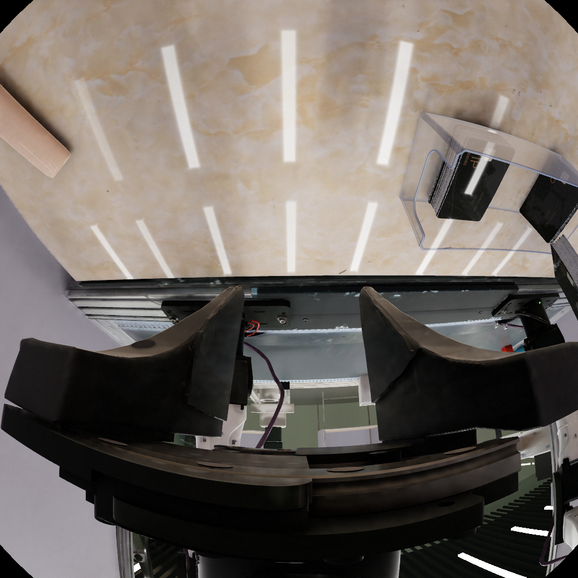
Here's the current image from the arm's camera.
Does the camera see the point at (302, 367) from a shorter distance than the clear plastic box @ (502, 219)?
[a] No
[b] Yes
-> [a] No
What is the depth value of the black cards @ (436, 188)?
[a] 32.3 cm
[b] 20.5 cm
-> [b] 20.5 cm
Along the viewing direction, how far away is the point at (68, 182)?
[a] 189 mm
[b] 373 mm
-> [a] 189 mm
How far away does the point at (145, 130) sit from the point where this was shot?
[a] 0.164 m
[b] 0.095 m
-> [a] 0.164 m
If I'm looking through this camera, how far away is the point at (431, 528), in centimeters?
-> 1.9 cm
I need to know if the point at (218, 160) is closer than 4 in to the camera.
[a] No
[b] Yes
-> [a] No
